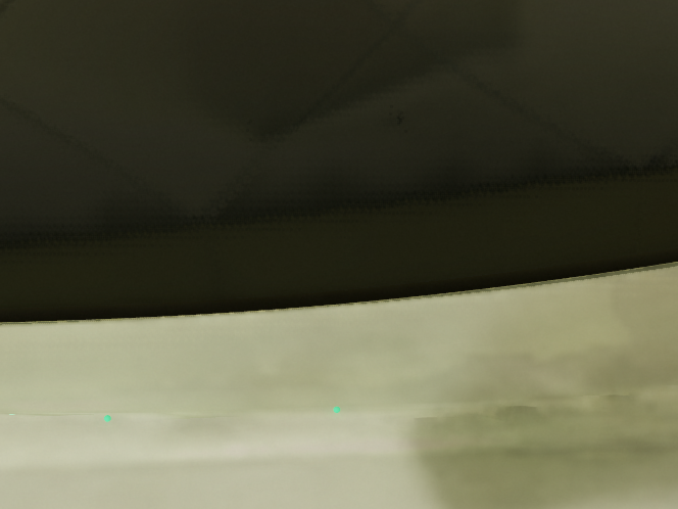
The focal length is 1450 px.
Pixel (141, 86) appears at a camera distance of 288 mm.
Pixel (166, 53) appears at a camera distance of 297 mm.
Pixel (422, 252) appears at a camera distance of 253 mm.
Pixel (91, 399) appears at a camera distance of 218 mm.
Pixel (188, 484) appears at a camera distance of 222 mm.
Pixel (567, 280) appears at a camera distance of 244 mm.
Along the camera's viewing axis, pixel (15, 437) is 215 mm out.
